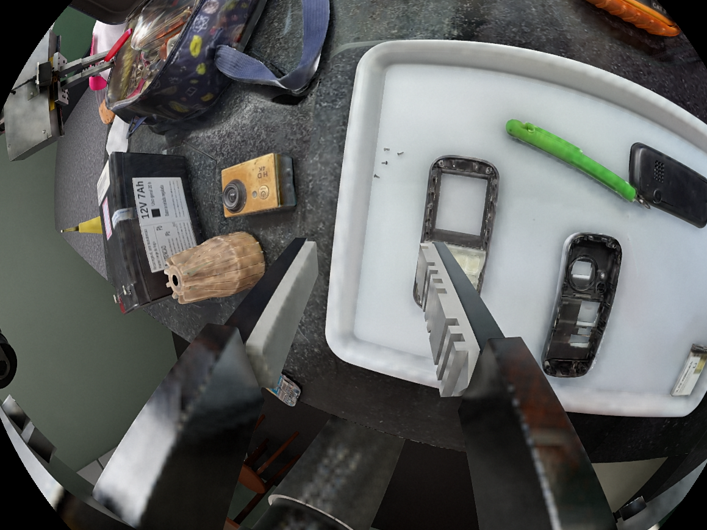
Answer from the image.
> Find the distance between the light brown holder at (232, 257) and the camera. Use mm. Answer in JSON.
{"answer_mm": 202}
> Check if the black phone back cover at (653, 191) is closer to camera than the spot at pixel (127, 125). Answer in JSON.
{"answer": true}
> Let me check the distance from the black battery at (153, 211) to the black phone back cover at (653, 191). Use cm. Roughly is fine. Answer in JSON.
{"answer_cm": 41}
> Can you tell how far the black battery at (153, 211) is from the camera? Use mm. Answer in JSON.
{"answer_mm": 213}
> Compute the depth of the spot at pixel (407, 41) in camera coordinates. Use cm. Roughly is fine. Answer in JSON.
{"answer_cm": 14}
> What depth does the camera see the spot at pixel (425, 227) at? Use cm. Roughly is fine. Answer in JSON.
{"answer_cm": 17}
